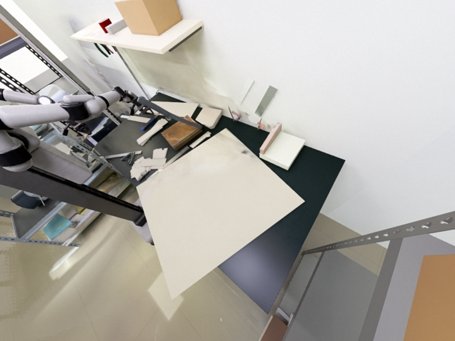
[INFO] distance between the very large cardboard sheet at [242, 203] and the long cardboard strip at [145, 135]: 868 millimetres
[INFO] the very large cardboard sheet at [242, 203] width: 669 millimetres
[INFO] farther target (the combination square at [129, 161], the very large cardboard sheet at [242, 203]): the combination square
